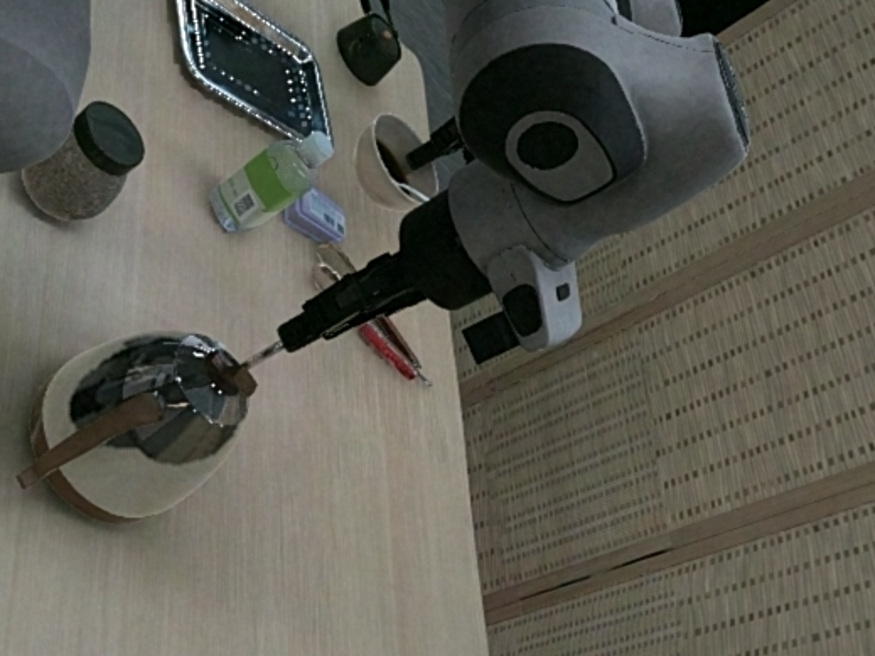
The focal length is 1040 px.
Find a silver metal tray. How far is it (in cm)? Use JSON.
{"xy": [230, 27], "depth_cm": 133.2}
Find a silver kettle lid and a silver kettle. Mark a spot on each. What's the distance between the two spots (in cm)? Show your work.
Silver kettle lid: at (206, 356), depth ≈ 82.2 cm
Silver kettle: at (123, 449), depth ≈ 82.2 cm
Gap in the image plane ≈ 9.8 cm
Depth gap = 82.2 - 82.2 = 0.0 cm
Straight-line distance = sqrt(gap in the image plane^2 + depth gap^2) = sqrt(9.8^2 + 0.0^2) = 9.8 cm
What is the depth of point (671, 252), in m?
1.953
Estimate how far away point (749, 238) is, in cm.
184.3
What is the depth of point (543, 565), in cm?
188.9
